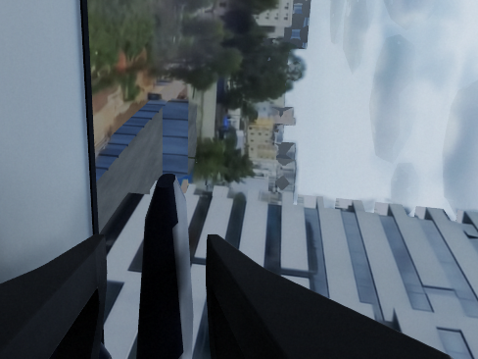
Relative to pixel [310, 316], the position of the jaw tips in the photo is higher.
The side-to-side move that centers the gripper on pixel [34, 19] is 3 cm left.
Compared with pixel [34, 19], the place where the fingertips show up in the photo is lower.
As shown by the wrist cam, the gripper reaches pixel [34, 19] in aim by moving up.
